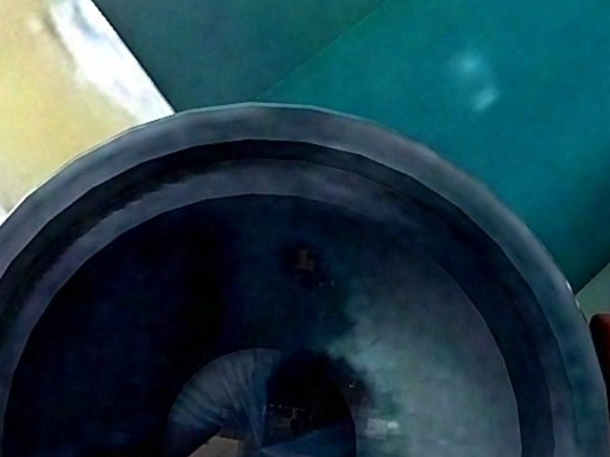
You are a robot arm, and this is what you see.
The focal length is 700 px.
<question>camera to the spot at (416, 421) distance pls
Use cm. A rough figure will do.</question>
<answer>7</answer>
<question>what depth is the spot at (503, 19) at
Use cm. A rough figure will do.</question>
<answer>20</answer>
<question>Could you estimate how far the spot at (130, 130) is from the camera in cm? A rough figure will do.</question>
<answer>7</answer>
